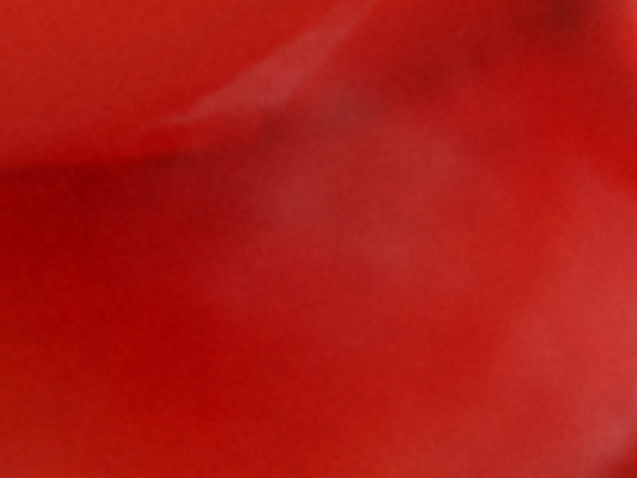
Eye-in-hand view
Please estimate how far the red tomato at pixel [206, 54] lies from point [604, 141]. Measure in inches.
0.9 in.
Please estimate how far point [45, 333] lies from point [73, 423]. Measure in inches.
0.2 in.
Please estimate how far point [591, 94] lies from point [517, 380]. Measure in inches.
0.6 in.
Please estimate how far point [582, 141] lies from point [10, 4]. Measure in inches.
1.2 in.
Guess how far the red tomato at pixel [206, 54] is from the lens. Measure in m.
0.073 m.
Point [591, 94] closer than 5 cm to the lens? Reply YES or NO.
NO.
